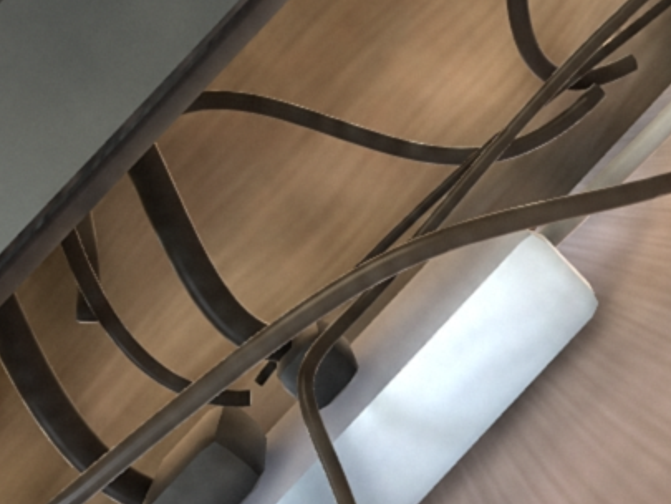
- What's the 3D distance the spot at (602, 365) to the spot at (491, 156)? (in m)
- 0.057 m.
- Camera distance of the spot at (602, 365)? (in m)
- 0.132 m.
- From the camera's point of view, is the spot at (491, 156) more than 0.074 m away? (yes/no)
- Yes.
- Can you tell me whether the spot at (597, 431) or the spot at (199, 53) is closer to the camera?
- The spot at (199, 53).
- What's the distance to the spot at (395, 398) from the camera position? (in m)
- 0.143 m.
